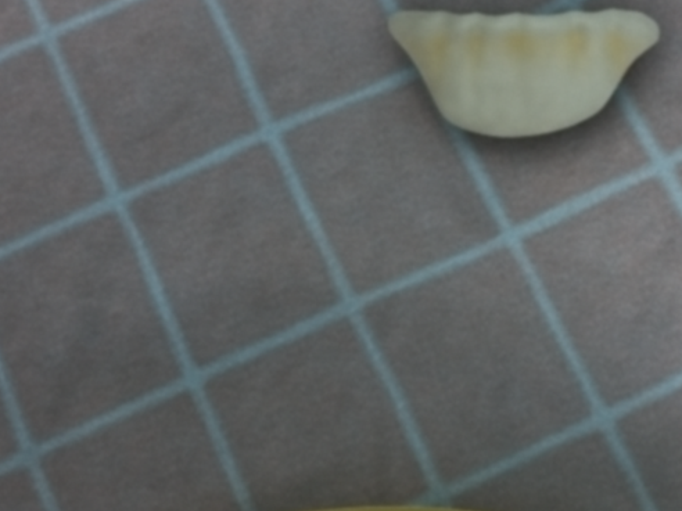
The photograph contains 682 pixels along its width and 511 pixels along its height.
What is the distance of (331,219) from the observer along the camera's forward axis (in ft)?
0.872

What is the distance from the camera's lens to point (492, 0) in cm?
27.6

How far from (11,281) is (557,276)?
4.91 inches

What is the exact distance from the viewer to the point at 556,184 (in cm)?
26.0

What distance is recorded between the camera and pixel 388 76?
274 millimetres

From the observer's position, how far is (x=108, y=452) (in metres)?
0.258

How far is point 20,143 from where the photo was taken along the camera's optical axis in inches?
11.16

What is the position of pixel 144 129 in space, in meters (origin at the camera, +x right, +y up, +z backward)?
(-0.046, 0.029, -0.280)

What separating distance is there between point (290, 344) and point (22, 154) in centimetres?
8.0

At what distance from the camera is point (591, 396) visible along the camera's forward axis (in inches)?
9.62

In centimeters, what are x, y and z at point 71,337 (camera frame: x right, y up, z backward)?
(-6.0, -1.9, -26.7)

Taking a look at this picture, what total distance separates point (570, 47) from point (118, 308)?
0.382ft

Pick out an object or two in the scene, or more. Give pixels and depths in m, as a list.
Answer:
- white dumpling [527, 64]: 0.244 m

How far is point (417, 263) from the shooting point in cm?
25.9

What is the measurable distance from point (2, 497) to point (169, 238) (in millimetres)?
68
